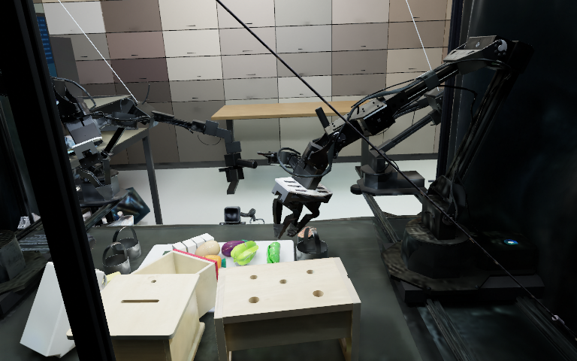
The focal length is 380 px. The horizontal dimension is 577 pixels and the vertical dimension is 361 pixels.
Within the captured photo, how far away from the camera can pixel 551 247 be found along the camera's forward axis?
67.1cm

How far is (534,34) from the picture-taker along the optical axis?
0.70 m

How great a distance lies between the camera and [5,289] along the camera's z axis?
0.74 metres

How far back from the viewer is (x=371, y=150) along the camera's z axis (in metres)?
1.29

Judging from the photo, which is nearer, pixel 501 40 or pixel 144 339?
pixel 144 339

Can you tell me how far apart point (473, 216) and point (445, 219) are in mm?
277

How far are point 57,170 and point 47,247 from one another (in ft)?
2.97

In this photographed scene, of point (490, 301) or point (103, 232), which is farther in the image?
point (103, 232)

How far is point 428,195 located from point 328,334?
389mm

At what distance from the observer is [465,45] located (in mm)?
697

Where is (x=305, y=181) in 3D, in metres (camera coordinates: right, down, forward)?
(0.032, 0.002, 0.713)

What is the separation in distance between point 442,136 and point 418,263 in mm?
425

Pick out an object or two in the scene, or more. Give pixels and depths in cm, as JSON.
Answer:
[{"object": "wooden box", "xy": [248, 308], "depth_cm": 53.1}, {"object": "green pea pod toy", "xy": [276, 257], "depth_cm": 84.8}, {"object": "small metal container", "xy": [110, 268], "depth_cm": 83.9}]

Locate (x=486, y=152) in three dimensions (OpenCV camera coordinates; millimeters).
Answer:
(452, -64, 861)

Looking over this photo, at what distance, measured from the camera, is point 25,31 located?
0.784 feet

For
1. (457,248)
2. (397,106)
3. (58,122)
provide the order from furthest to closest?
(457,248)
(397,106)
(58,122)

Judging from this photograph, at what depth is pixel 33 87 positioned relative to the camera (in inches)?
9.68

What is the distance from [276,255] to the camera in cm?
85.1
